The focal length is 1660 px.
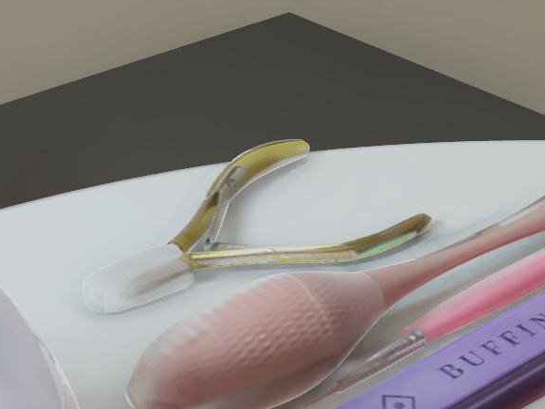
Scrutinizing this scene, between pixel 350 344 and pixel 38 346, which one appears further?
pixel 350 344

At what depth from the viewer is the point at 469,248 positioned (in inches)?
19.33

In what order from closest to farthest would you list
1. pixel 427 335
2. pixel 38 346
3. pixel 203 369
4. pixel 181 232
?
pixel 38 346 < pixel 203 369 < pixel 427 335 < pixel 181 232

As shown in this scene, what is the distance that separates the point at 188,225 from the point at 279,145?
57 millimetres

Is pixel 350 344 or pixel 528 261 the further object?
pixel 528 261

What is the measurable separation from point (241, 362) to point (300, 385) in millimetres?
20

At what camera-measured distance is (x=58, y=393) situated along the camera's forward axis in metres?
0.314

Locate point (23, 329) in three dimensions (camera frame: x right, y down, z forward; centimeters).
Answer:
(-4.8, 2.4, 32.0)

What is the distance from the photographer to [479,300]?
0.479 meters

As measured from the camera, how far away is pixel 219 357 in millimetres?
426

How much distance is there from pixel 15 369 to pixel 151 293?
182 millimetres

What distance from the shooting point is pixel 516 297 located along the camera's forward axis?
1.596ft

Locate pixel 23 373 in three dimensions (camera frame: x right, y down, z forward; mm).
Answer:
(-46, 31, 307)

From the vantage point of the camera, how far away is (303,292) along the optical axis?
0.442m

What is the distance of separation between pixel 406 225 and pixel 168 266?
3.01 inches

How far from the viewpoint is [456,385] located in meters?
0.435

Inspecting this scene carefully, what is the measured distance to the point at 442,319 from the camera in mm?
472
